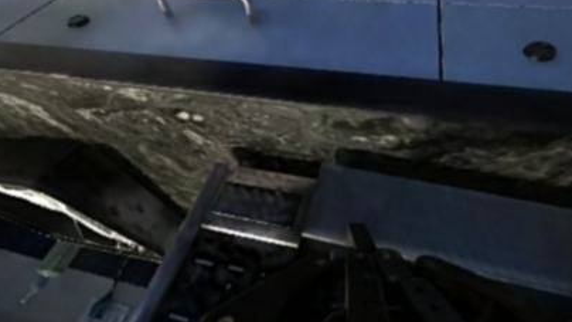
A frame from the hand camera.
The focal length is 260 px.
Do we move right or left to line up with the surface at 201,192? left
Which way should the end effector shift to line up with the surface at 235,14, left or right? left
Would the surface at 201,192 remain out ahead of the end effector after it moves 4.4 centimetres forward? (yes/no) yes
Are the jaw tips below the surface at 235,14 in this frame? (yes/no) yes
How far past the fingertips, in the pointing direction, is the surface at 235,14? 18.9 centimetres
